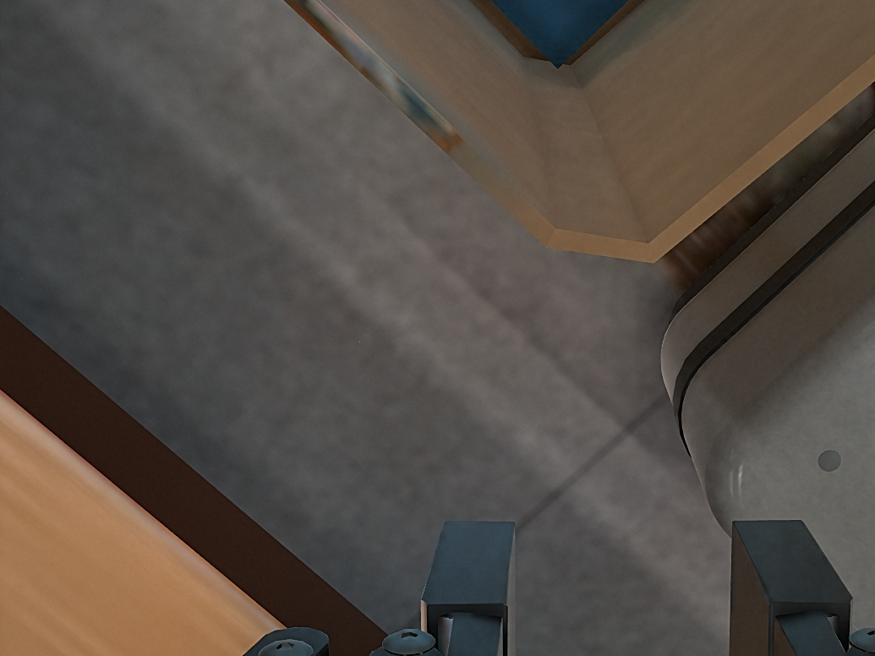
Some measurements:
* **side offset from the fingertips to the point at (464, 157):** 3.6cm to the left
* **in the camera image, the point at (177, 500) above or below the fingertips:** Above
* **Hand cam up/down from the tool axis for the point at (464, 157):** Up
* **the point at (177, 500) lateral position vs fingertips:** 5.9cm to the left
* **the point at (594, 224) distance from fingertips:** 35.7cm
